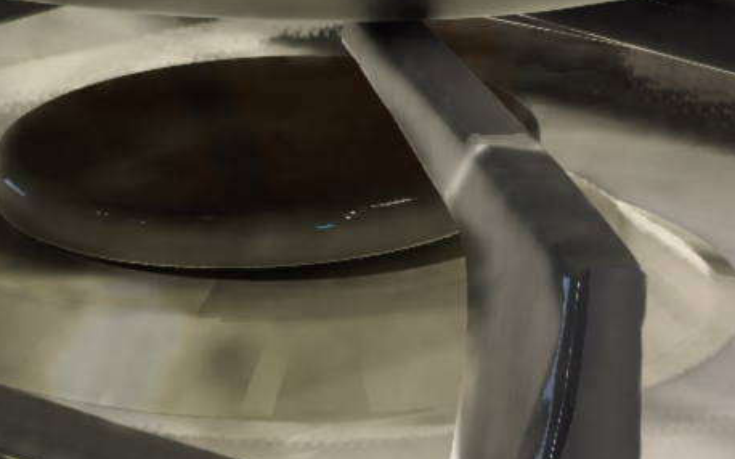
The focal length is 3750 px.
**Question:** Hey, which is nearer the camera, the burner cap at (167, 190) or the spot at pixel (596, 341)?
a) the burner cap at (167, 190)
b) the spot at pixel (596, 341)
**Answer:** b

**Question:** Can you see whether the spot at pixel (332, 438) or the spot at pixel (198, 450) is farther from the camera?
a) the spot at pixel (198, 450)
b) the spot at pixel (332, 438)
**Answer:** b

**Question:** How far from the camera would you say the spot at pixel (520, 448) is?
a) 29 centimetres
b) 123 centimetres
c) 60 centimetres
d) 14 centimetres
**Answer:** a

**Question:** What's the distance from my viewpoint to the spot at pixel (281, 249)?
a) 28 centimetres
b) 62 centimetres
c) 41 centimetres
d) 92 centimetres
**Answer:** c

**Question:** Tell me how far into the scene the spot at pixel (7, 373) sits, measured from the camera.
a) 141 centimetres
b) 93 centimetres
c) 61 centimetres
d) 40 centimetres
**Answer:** d

